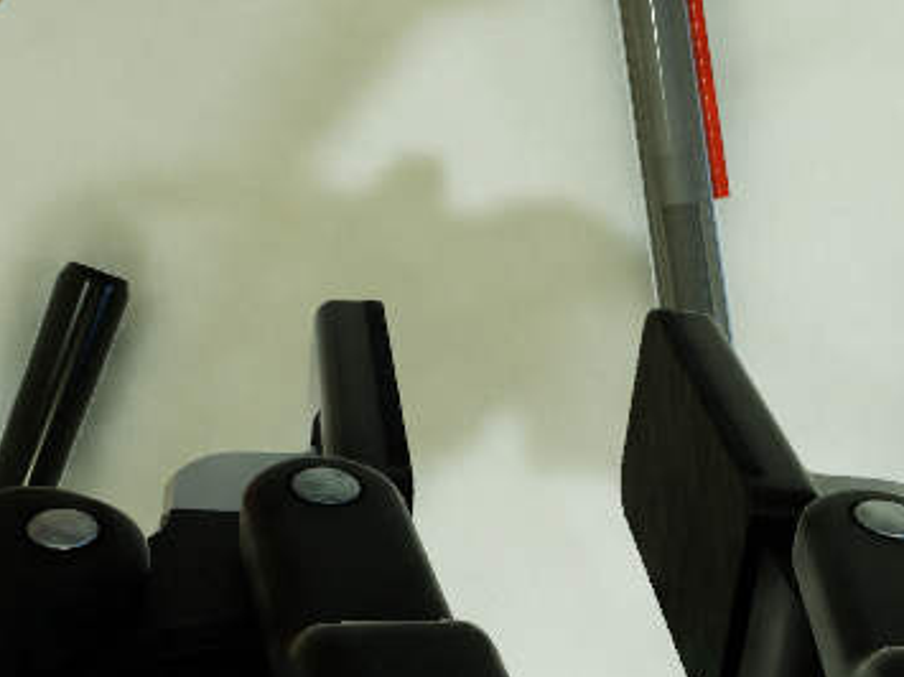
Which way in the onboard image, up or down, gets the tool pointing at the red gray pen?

up

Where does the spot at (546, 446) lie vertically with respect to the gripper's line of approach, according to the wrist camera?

2 inches down

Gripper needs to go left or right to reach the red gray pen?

right

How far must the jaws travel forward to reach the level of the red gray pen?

3 inches

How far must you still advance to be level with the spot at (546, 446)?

3 inches

